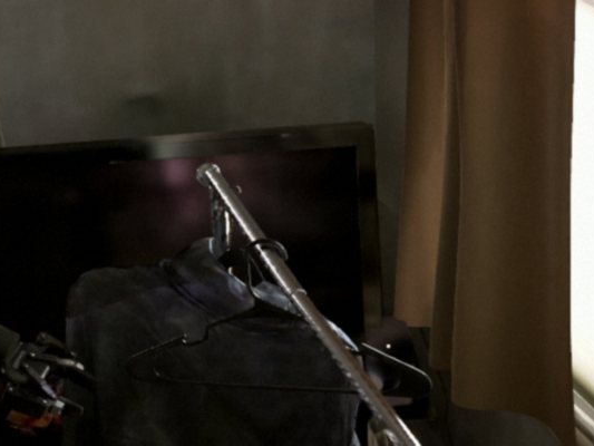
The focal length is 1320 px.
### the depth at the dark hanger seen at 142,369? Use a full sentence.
The distance from the camera to the dark hanger seen at 142,369 is 1.79 m.

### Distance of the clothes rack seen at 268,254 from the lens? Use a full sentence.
In this image, the depth of the clothes rack seen at 268,254 is roughly 1.65 m.

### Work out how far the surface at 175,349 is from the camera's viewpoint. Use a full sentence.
The range from the camera to the surface at 175,349 is 1.92 m.

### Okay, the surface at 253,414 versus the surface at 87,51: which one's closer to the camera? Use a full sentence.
The surface at 253,414 and the surface at 87,51 differ in depth, and the closer of them is the surface at 253,414.

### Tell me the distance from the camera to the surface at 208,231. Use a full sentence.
The camera is separated from the surface at 208,231 by 3.08 m.

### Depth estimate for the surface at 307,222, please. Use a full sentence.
The surface at 307,222 has a depth from the camera of 3.07 m.

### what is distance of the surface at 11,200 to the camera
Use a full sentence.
From the viewpoint of this photo, the surface at 11,200 is 3.05 m away.

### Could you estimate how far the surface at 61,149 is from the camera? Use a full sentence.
The z-distance from the camera to the surface at 61,149 is 2.98 m.

